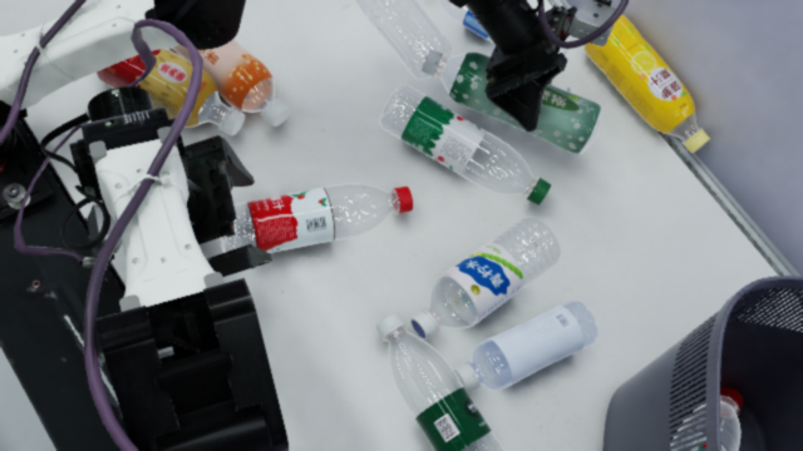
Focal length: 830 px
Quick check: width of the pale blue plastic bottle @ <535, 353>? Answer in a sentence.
The pale blue plastic bottle @ <535, 353> has a width of 5.4 centimeters.
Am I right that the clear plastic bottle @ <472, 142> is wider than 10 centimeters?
Nope.
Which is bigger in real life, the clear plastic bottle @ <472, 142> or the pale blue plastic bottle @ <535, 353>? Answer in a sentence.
For the clear plastic bottle @ <472, 142> versus the pale blue plastic bottle @ <535, 353>, the larger object is the clear plastic bottle.
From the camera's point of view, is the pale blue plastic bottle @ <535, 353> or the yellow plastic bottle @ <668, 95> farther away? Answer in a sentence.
In terms of distance to the camera, between the yellow plastic bottle @ <668, 95> and the pale blue plastic bottle @ <535, 353> the larger belongs to the yellow plastic bottle.
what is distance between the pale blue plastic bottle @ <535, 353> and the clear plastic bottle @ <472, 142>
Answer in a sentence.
The Euclidean distance from the pale blue plastic bottle @ <535, 353> to the clear plastic bottle @ <472, 142> measures 26.6 centimeters.
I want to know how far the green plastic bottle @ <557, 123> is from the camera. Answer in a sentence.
The photo places the green plastic bottle @ <557, 123> at a depth of 98.2 centimeters.
